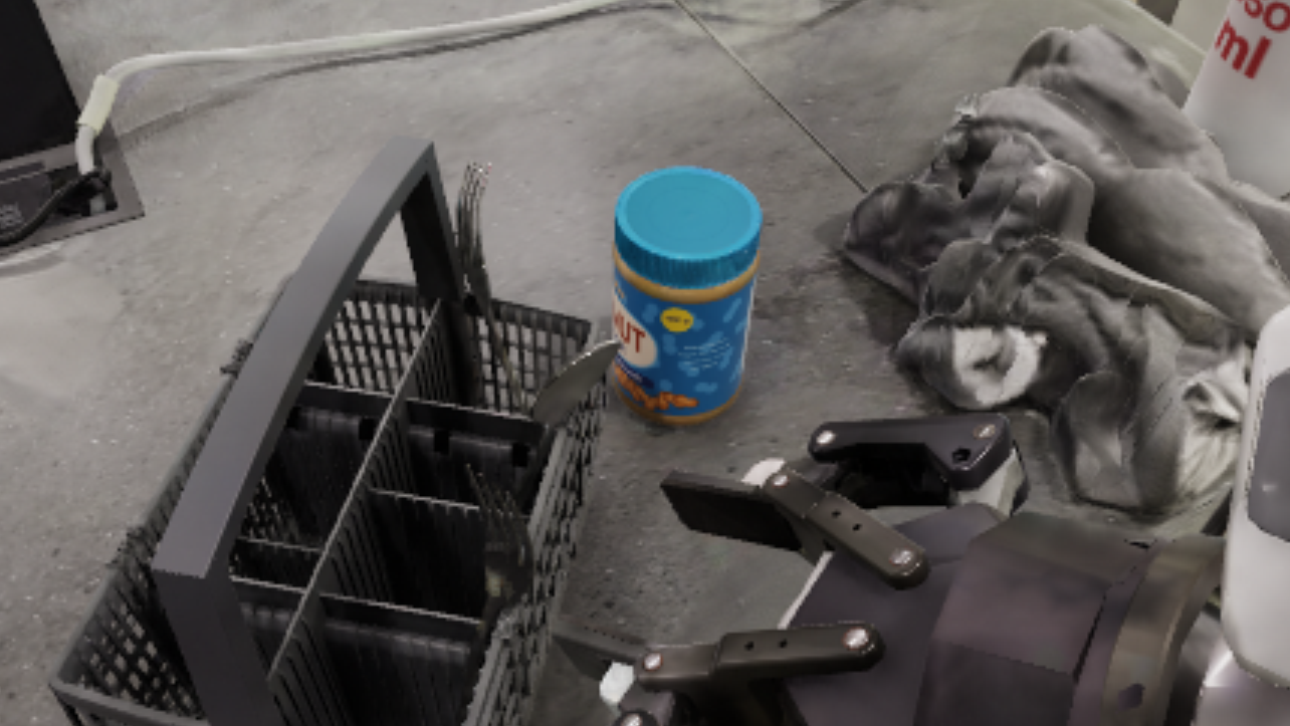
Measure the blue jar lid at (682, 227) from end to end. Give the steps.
Real span: about 7.0 cm
Edge pixels: (615, 227), (759, 227)
Apparent span = 759 - 615 = 144 px
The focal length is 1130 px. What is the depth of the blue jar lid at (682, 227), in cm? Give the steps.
Distance from the camera = focal length * real span / apparent span = 1130 * 7.0 / 144 = 54.9 cm
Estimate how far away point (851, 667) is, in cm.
26.7
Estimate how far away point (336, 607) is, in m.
0.429
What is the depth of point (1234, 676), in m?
0.196
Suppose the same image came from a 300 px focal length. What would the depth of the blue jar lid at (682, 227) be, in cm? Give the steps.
Distance from the camera = focal length * real span / apparent span = 300 * 7.0 / 144 = 14.6 cm
